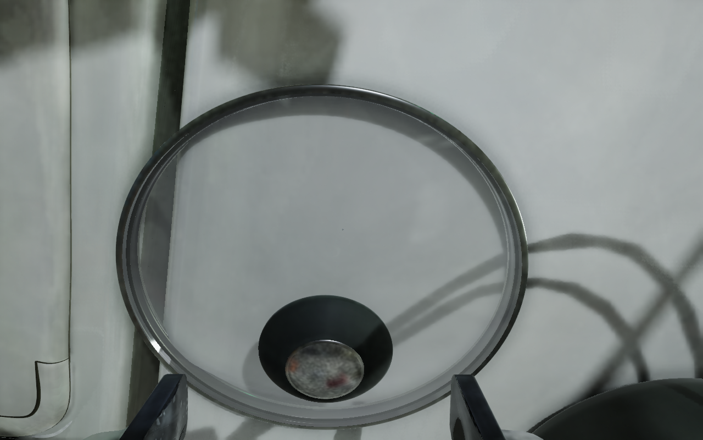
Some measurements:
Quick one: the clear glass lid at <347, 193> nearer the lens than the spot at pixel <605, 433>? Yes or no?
yes
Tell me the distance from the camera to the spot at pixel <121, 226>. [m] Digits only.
0.213
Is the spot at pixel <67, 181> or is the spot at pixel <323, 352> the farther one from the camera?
spot at pixel <67, 181>
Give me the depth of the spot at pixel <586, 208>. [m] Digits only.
0.222
